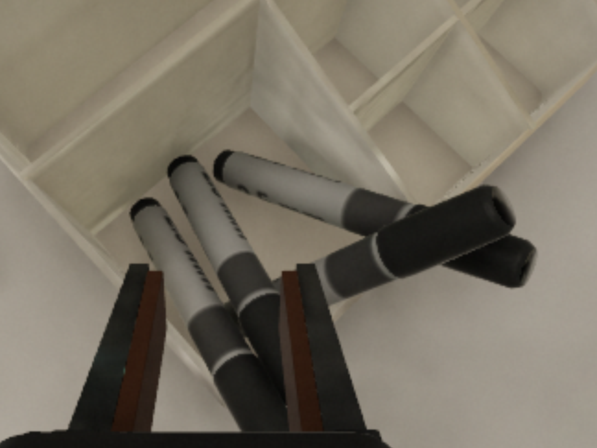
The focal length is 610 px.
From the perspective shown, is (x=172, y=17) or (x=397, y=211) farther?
(x=172, y=17)

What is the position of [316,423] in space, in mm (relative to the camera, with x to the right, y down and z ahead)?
(2, 28, 87)

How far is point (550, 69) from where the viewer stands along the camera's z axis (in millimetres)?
309

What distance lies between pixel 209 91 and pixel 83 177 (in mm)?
63

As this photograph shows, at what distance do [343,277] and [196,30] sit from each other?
0.537 feet

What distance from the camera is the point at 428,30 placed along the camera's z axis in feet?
0.852

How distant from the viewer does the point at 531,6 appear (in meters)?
0.290

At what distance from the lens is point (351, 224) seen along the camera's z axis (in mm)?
239

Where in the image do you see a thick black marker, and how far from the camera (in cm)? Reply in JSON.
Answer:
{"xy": [406, 238], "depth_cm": 20.3}

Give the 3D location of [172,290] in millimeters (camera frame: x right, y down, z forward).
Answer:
(-50, 26, 239)

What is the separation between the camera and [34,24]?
223 millimetres

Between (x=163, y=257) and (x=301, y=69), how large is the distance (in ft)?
0.306

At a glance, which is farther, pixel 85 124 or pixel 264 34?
pixel 264 34

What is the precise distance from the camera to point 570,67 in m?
0.299

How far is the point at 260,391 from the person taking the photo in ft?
0.664

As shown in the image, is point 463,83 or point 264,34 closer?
point 264,34

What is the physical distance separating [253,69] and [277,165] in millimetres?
43

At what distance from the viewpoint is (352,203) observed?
9.37 inches
